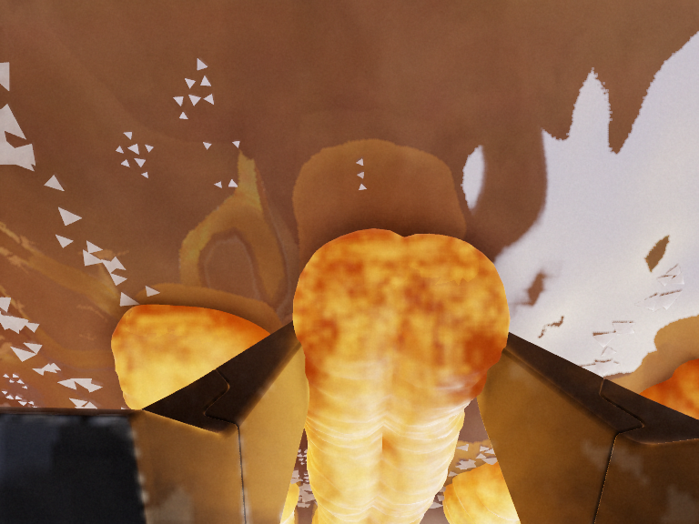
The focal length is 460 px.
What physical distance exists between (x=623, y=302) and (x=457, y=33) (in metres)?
0.082

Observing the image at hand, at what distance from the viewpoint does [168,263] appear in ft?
0.368

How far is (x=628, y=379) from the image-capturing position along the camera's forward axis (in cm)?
14.0

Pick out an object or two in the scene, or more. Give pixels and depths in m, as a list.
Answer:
- dough stick [410, 372]: 0.087 m

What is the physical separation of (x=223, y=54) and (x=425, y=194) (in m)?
0.047

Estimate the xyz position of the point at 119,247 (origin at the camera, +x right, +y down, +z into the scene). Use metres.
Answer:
(-0.055, -0.003, 0.110)

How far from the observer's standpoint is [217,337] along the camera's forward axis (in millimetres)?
118

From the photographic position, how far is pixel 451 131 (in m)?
0.090

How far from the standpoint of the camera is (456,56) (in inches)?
3.19

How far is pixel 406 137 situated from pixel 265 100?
1.09 inches

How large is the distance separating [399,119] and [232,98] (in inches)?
1.23

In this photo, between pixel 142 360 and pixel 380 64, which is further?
pixel 142 360

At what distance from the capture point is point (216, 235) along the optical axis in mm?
107

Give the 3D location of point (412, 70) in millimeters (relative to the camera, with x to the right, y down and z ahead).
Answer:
(11, -34, 82)

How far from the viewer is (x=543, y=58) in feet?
0.263

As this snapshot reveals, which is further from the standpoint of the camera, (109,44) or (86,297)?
(86,297)

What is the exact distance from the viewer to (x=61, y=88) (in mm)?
86

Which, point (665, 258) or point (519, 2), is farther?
point (665, 258)
